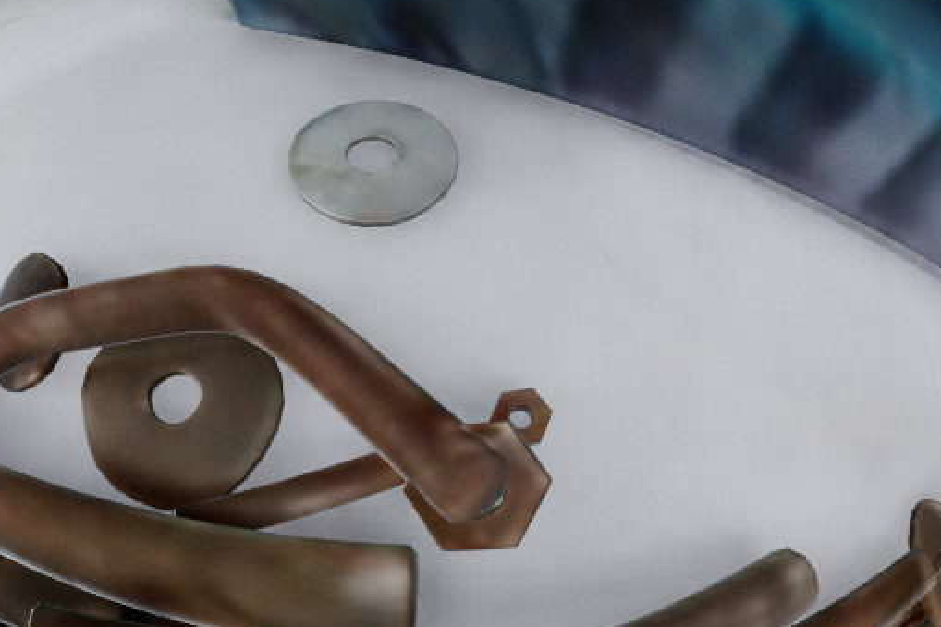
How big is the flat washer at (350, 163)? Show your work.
Real size ≈ 2.7 cm
Edges: (288, 163), (458, 163)
Apparent size = 458 - 288 = 170 px
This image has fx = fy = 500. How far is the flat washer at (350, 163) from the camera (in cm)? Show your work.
Distance from the camera = focal length * real size / apparent size = 500 * 2.7 / 170 = 7.9 cm
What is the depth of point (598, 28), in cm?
7.3
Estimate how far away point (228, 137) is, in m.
0.083
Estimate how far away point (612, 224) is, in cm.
7.7
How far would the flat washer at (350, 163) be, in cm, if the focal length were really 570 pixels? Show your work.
Distance from the camera = focal length * real size / apparent size = 570 * 2.7 / 170 = 9.1 cm
